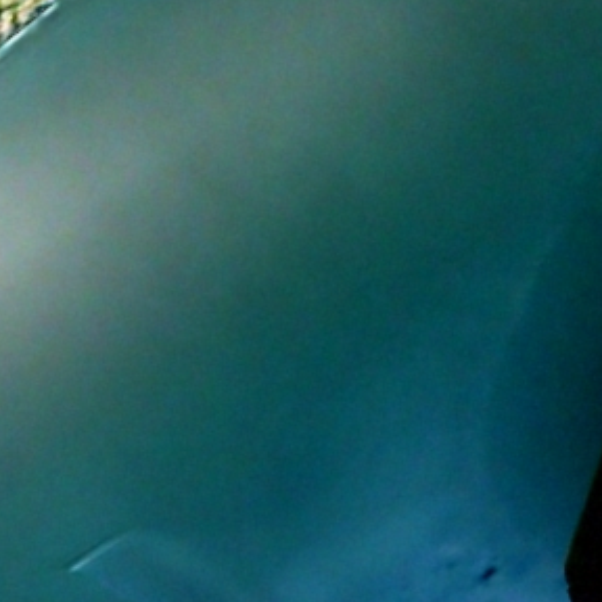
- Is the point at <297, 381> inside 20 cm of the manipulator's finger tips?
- Yes.
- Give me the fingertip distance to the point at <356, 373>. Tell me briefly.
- My estimate: 15.5 cm.
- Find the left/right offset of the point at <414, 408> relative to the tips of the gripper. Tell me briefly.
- 5.8 cm right, roughly.
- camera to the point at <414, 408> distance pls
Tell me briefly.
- Looks like 28.2 cm.
